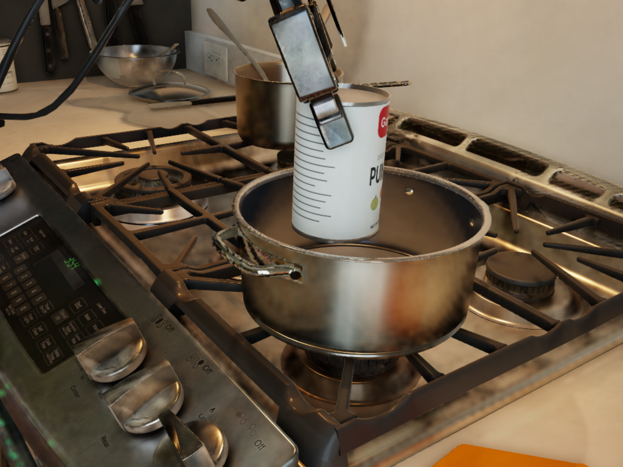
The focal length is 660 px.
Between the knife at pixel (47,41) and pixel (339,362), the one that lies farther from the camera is the knife at pixel (47,41).
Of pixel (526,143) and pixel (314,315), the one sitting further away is pixel (526,143).
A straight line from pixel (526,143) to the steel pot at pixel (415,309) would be 56.1 cm long.
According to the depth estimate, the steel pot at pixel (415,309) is 50.5 cm from the camera.
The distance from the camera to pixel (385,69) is 119.4 cm.
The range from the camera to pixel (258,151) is 121.4 cm.
